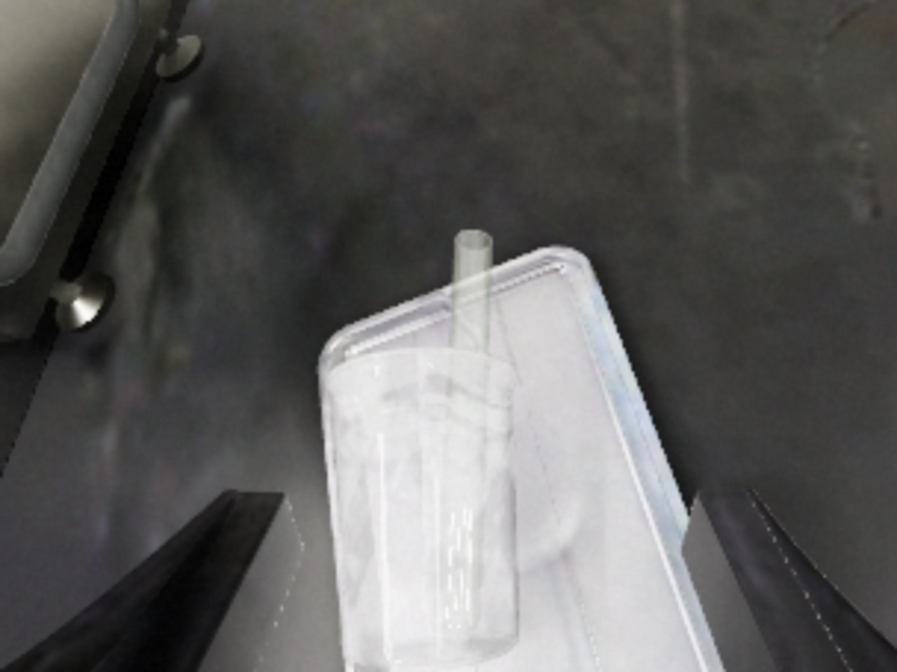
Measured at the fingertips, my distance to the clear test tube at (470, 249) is 6.3 inches.
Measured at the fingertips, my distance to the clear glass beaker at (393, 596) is 2.6 inches.
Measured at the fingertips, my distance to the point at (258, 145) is 14.9 inches.
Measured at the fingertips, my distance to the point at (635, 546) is 4.4 inches.
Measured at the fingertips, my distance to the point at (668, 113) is 10.1 inches.
